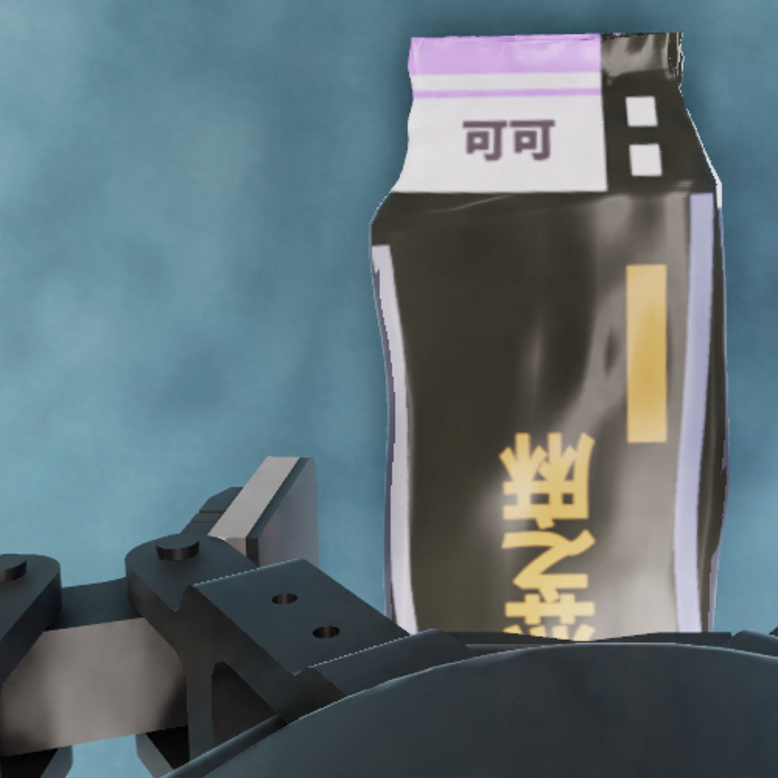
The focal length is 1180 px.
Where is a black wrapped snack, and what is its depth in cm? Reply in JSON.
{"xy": [529, 179], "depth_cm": 17.0}
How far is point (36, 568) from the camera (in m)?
0.135
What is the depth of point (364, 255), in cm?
20.8
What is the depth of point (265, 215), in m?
0.207
